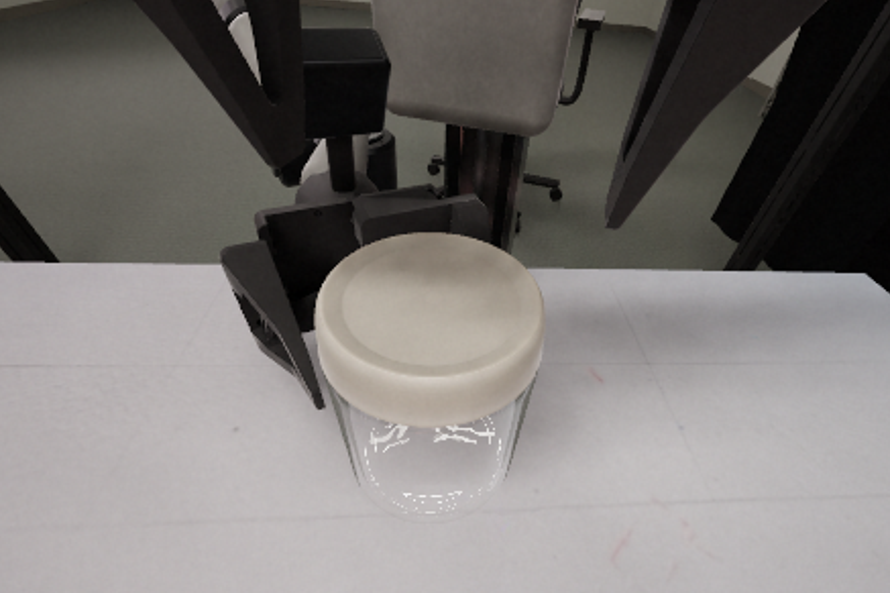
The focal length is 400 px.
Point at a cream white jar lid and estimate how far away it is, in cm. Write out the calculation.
Position in the image: (465, 310)
Endpoints: (315, 330), (545, 330)
Apparent size = 545 − 315 = 230 px
True size ≈ 7.3 cm
Depth = focal length × true size / apparent size = 400 × 7.3 / 230 = 12.7 cm
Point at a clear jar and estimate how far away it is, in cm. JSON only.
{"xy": [436, 475], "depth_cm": 14.9}
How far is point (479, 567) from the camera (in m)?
0.18
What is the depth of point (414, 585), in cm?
17.2
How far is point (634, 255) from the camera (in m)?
1.57
